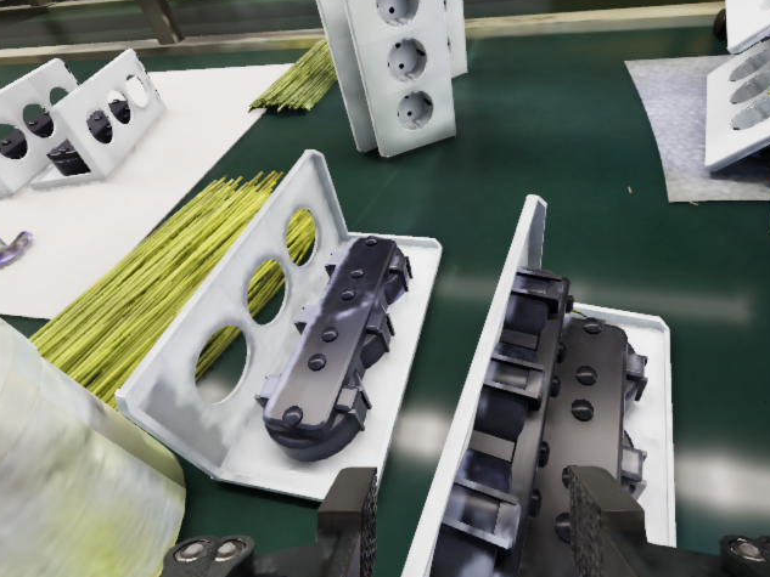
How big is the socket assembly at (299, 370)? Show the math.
True size ≈ 18.9 cm
Opposite edges: (216, 480), (403, 235)
Size in the image = √((403 − 216)² + (480 − 235)²) = 308 px
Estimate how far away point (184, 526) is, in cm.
20.4
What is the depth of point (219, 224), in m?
0.339
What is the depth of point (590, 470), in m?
0.088
